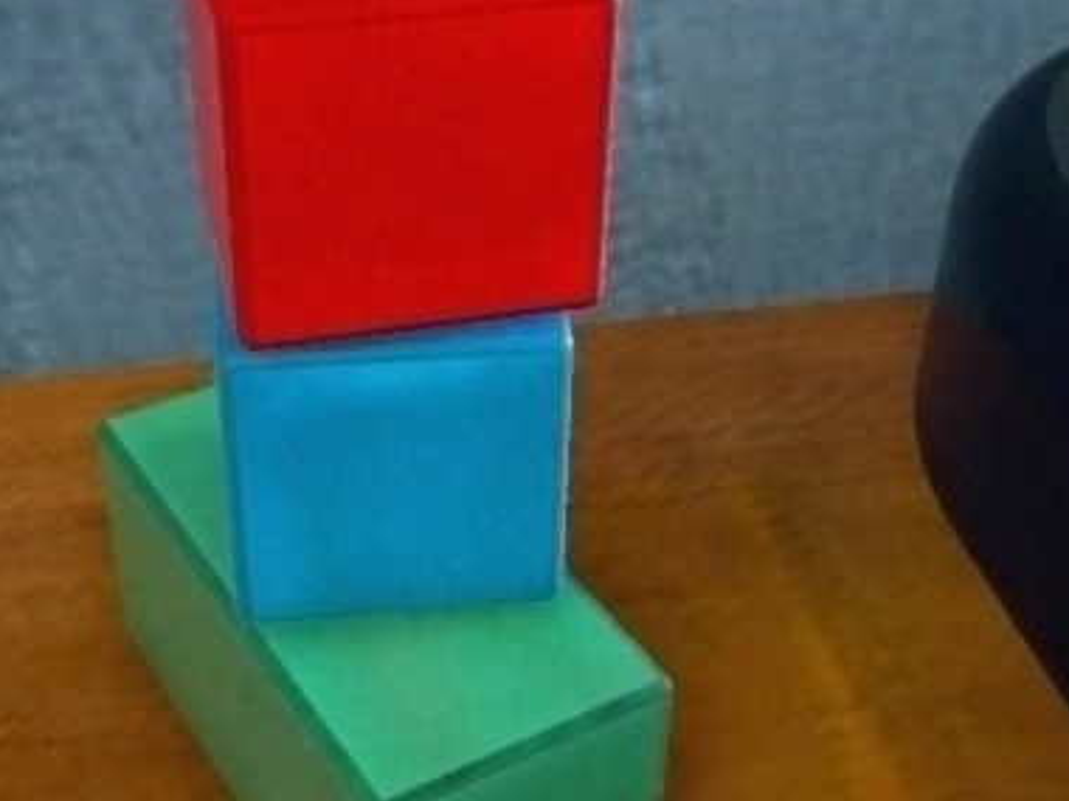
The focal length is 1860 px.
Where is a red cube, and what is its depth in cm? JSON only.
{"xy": [412, 200], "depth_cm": 14.2}
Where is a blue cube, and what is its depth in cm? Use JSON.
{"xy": [476, 482], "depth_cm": 15.8}
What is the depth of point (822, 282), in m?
0.268
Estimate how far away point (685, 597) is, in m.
0.214
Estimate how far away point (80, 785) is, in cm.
18.9
